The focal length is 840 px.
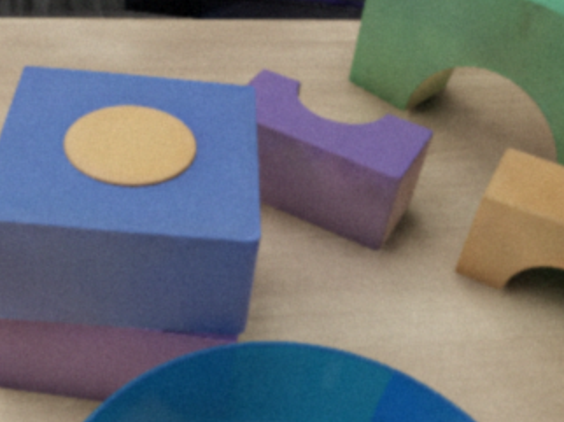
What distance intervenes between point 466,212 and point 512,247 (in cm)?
5.0

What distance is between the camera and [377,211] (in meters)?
0.32

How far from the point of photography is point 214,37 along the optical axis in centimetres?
44.7

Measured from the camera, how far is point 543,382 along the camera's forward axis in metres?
0.30

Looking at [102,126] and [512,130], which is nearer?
[102,126]

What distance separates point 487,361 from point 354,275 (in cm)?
5.7

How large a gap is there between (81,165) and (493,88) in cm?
27.5

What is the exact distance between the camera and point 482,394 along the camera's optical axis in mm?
288

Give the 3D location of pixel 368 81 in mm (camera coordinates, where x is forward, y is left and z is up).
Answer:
(422, -42, 64)

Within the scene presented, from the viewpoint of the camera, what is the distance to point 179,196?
0.745 ft

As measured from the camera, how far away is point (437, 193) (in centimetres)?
37.0

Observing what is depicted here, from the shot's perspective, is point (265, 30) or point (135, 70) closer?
point (135, 70)

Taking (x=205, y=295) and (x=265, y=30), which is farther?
(x=265, y=30)

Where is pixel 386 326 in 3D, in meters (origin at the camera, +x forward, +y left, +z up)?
(0.306, -0.037, -0.042)

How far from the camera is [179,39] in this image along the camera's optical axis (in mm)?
441

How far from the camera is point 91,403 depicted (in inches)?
10.27

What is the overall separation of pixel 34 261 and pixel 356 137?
14.9 centimetres
